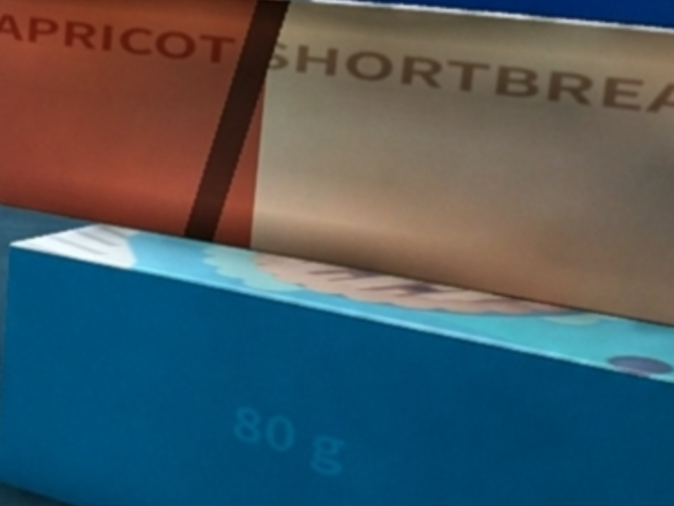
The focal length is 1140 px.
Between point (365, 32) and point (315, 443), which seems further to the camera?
point (365, 32)

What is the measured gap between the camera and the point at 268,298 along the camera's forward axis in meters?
0.197

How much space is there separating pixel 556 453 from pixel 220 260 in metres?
0.078

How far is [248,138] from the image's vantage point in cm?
22.9

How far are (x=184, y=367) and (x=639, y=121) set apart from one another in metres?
0.092

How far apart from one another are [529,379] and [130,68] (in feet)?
0.369

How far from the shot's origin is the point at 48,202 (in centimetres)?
25.2

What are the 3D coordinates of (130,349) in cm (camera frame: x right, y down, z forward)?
(-3.8, 1.8, 21.2)

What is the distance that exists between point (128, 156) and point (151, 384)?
0.055 meters

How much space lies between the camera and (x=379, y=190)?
0.716ft

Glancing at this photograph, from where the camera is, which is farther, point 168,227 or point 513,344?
point 168,227

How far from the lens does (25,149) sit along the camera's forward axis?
0.253 metres

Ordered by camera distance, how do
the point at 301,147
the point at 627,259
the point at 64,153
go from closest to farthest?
the point at 627,259, the point at 301,147, the point at 64,153

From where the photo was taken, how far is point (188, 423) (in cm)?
20.8

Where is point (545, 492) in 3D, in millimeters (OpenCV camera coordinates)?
(33, 38, 178)

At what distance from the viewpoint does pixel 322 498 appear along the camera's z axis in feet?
0.645

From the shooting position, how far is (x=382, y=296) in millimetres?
203
